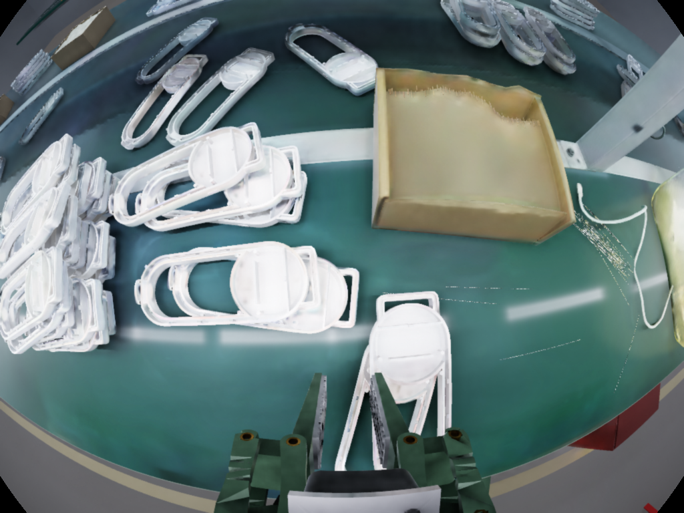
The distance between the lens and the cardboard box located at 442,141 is 21 centimetres.
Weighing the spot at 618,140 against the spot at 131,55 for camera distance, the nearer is the spot at 618,140.
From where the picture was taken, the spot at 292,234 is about 25 centimetres away.
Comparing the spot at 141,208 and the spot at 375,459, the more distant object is the spot at 141,208.
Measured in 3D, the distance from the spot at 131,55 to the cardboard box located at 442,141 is 60 centimetres.
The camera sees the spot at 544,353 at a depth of 22 centimetres.
